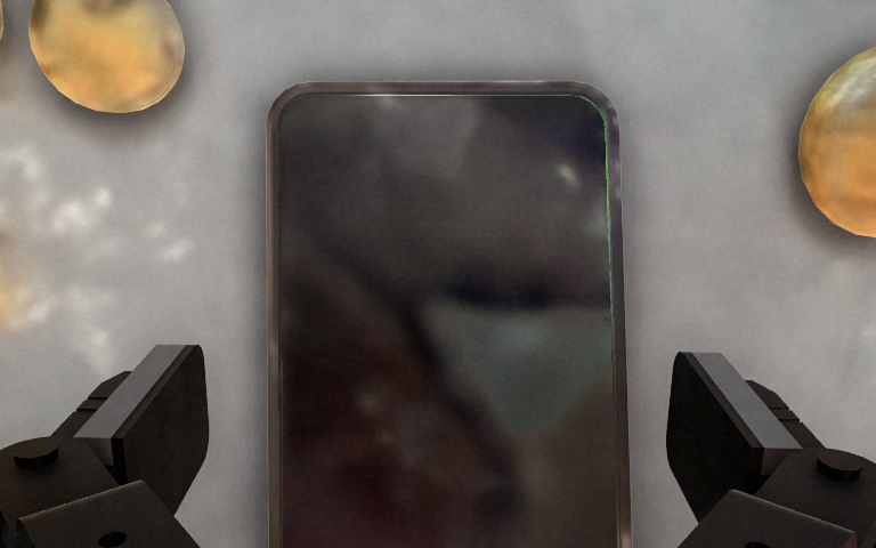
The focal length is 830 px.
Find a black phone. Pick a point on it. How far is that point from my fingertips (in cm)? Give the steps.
Where the fingertips would meet: at (438, 387), depth: about 15.2 cm
Black phone: at (383, 271), depth: about 17.2 cm
Ahead = object depth - fingertip depth = 17.2 - 15.2 = 2.0 cm
Right of the fingertips: about -1.1 cm
Down from the fingertips: about -2.1 cm
Total distance = sqrt(ahead^2 + right^2 + down^2) = sqrt(2.0^2 + (-1.1)^2 + (-2.1)^2) = 3.1 cm
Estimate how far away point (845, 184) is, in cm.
17.0
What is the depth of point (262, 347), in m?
0.183
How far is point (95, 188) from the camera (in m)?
0.183
